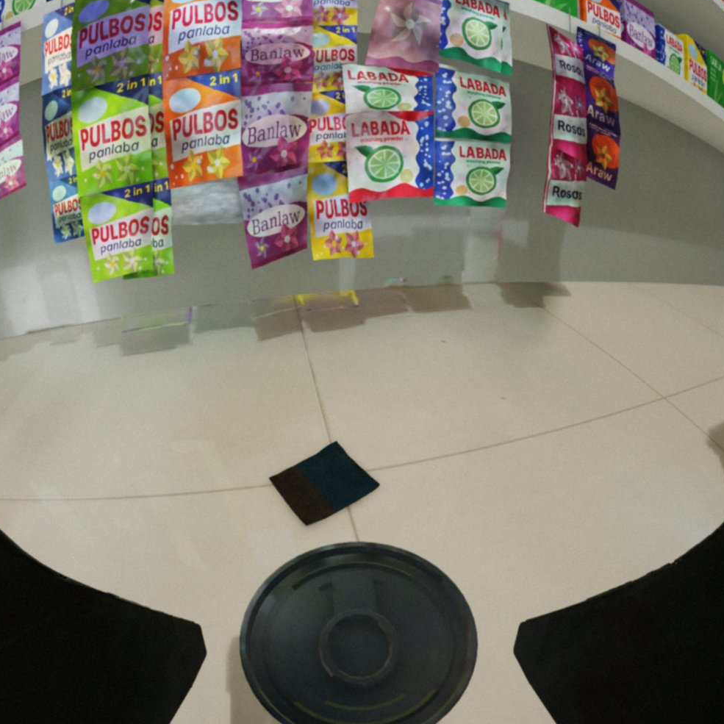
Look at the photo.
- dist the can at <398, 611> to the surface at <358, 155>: 56 cm
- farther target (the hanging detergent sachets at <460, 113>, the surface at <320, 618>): the hanging detergent sachets at <460, 113>
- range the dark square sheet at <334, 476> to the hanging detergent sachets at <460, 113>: 56 cm
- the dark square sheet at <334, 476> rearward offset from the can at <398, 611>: 34 cm
